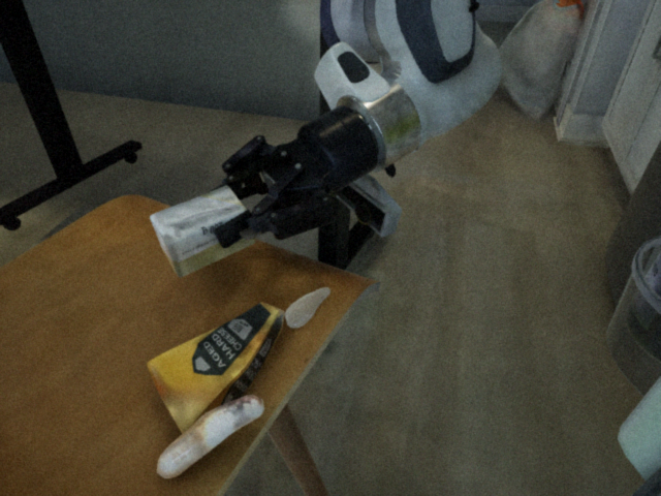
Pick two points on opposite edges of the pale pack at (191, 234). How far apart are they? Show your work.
True size ~ 7.1 cm
Opposite edges: (162, 247), (236, 216)
Size in the image = sqrt((236 - 162)**2 + (247 - 216)**2) = 80 px
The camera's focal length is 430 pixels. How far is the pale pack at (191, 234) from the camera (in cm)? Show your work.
Distance = focal length * true size / size in the image = 430 * 7.1 / 80 = 38.2 cm
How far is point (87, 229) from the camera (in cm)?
50.0
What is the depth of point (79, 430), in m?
0.33
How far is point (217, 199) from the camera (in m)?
0.40
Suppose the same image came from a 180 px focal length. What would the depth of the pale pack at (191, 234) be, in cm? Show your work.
Distance = focal length * true size / size in the image = 180 * 7.1 / 80 = 16.0 cm
